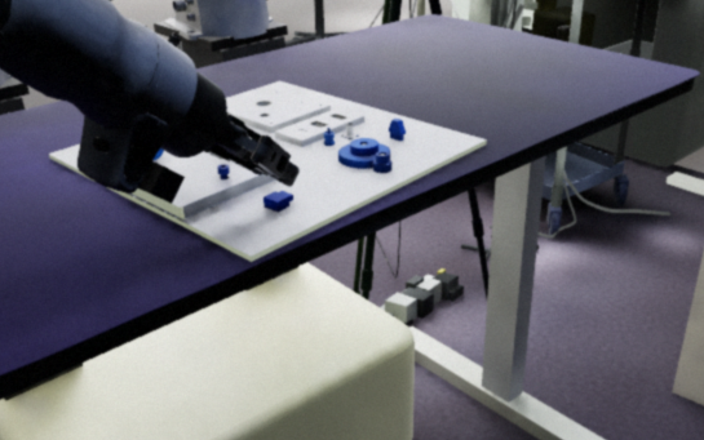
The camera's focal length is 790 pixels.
The camera's distance to the blue rectangular block at 278,201 comes out to 0.81 m.
The camera's distance to the spot at 257,227 comes out to 0.79 m.
The camera's distance to the cart at 558,187 comes out to 2.46 m.
The camera's distance to the light stand at 366,271 comes out to 1.71 m.
The camera's distance to the spot at 499,169 comes out to 0.96 m.
The camera's distance to the spot at 539,337 comes out to 2.03 m.
The camera is separated from the spot at 275,196 by 0.82 m.
The depth at the spot at 445,329 is 2.08 m.
